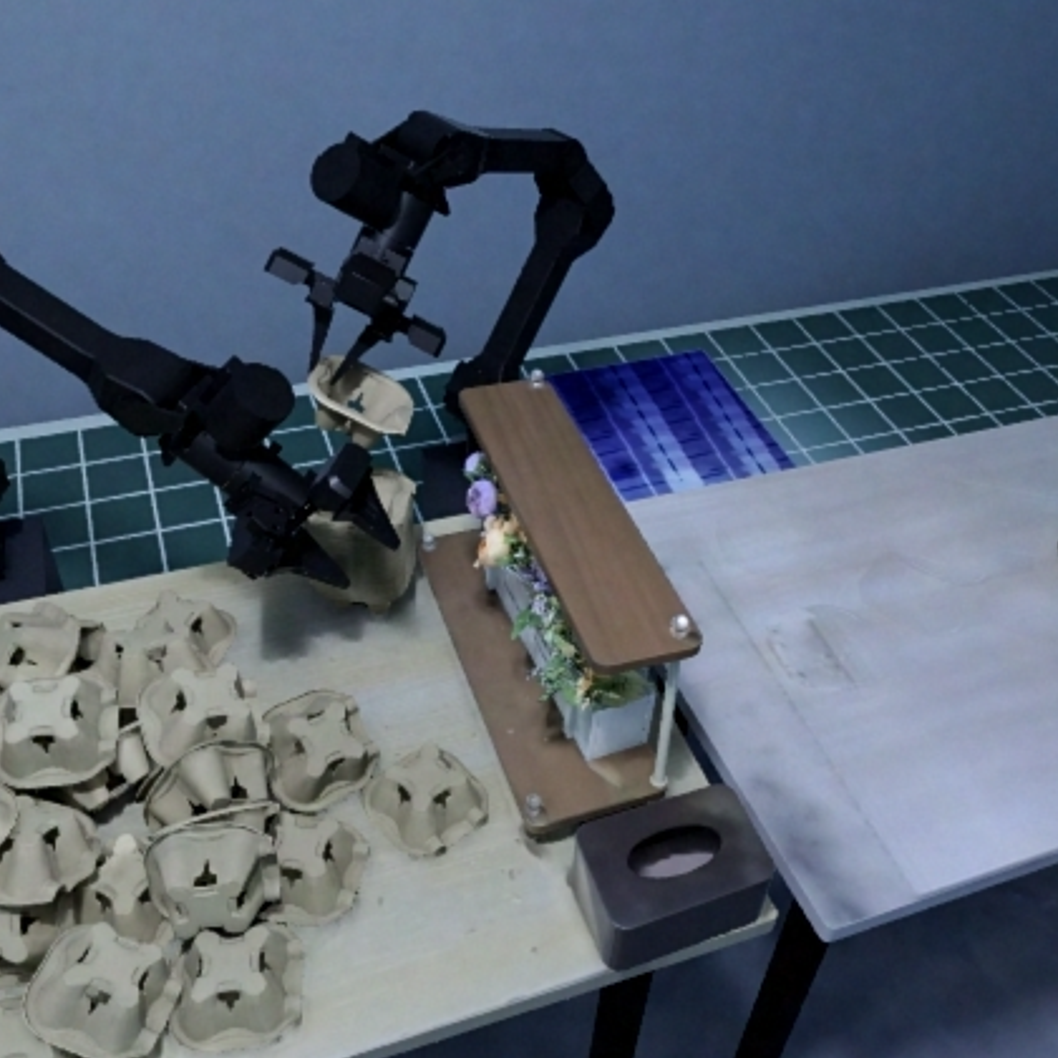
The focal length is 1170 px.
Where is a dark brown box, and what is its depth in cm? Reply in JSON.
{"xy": [676, 852], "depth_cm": 110.5}
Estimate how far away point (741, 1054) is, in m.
1.53
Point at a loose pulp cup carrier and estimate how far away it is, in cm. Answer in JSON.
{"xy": [202, 1026], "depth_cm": 94.3}
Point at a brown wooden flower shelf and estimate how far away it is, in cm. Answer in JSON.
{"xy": [615, 600], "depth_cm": 100.9}
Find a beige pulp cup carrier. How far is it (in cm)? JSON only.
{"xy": [366, 426], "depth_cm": 116.4}
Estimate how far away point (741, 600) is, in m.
1.36
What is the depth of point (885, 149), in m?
2.26
